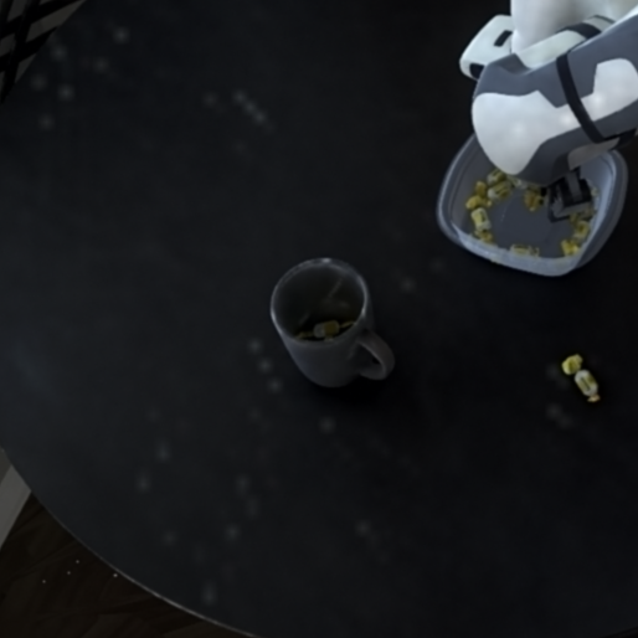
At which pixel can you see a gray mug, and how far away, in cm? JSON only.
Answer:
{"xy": [317, 299], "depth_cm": 100.5}

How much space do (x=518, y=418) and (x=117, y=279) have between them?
448mm

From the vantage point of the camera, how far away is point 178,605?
0.931 m

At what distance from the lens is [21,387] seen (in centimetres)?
107.0

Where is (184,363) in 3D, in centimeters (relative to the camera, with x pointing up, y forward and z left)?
(-4.4, 105.3, 13.4)

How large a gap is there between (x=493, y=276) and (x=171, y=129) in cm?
42.6

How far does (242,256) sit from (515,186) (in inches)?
11.68

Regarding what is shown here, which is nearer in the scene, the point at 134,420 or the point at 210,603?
the point at 210,603

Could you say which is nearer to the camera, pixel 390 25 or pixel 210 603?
pixel 210 603

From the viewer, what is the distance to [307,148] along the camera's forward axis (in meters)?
1.167

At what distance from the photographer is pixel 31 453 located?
40.56 inches

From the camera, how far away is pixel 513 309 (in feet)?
3.346

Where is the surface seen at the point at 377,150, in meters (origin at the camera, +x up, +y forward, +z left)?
(0.187, 1.148, -0.065)

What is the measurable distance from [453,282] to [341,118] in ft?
0.847

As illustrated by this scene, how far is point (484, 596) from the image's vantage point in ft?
2.913

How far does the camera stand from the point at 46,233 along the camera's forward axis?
116.6 cm

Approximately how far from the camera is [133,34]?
1.307 m

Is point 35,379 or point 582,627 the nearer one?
point 582,627
